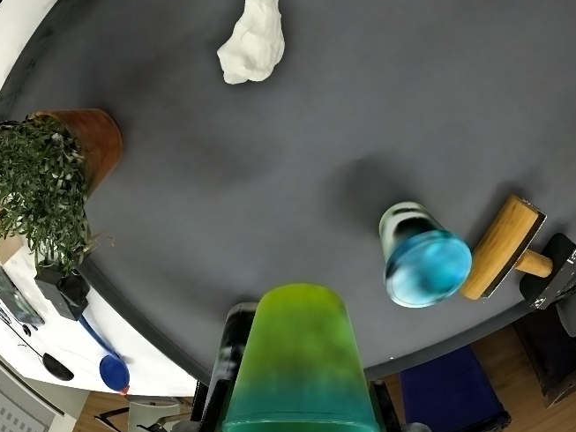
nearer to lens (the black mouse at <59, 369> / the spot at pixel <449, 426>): black mouse at <59, 369>
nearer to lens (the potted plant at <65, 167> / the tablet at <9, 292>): potted plant
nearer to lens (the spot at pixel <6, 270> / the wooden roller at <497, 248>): wooden roller at <497, 248>
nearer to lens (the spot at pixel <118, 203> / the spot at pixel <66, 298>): spot at pixel <118, 203>
